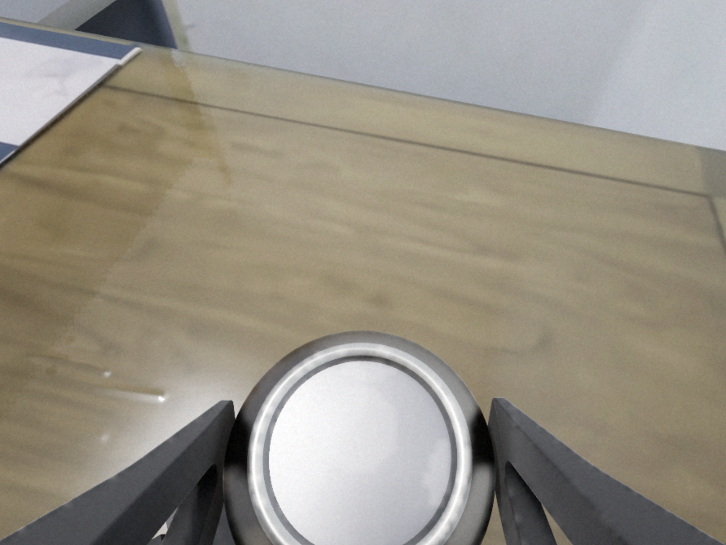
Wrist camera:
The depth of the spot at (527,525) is 0.091 m.
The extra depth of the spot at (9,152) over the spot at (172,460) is 0.427 m.
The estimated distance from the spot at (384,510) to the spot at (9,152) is 0.616 m.
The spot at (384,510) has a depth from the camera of 0.090 m.
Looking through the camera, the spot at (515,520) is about 0.092 m away.
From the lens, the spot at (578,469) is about 0.073 m away.
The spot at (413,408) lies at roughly 0.102 m from the camera.
